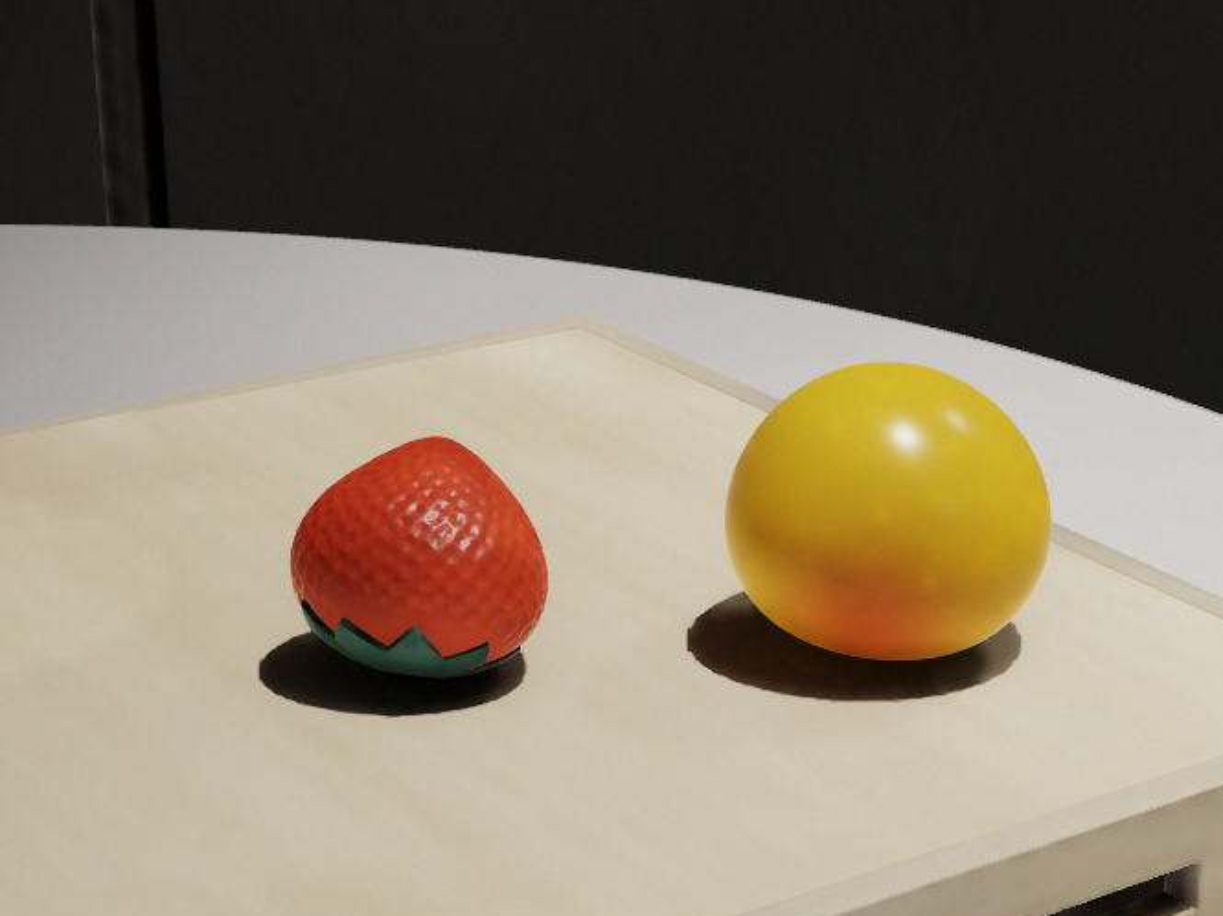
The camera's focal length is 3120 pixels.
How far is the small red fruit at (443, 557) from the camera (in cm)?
56.0
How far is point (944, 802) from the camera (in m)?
0.52
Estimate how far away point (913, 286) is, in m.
2.07
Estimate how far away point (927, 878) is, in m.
0.50
